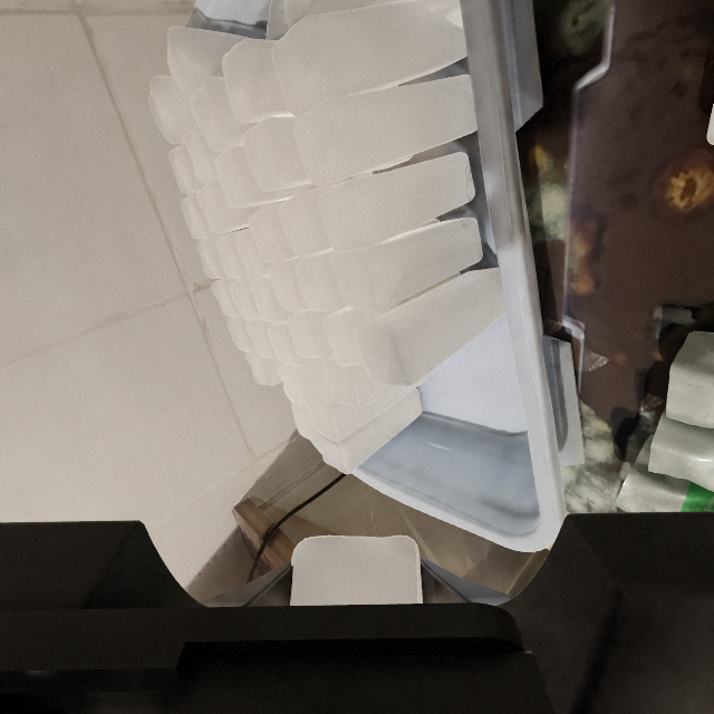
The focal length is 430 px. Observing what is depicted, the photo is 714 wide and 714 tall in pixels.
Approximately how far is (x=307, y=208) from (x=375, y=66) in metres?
0.09

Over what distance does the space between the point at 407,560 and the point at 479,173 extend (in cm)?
27.8

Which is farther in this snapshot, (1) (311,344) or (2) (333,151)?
(1) (311,344)

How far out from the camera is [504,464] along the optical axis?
39.4cm

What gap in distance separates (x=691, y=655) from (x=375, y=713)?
0.04 metres

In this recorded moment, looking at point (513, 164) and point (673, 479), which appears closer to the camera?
point (513, 164)

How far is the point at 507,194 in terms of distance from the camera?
219 mm

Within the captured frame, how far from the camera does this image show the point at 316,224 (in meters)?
0.29

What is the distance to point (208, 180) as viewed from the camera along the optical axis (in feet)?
1.20

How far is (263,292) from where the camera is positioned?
0.38 metres

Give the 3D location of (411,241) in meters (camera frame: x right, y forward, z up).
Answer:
(0.036, 0.284, 0.077)

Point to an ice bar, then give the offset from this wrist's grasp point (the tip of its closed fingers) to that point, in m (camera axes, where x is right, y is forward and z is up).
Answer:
[470, 305], offset (0.080, 0.149, 0.110)

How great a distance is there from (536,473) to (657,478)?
0.255ft

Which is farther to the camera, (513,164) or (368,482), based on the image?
(368,482)

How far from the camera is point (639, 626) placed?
0.139ft

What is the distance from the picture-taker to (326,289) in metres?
0.30

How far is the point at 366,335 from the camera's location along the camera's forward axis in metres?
0.27

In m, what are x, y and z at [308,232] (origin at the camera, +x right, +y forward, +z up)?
(-0.033, 0.294, 0.085)
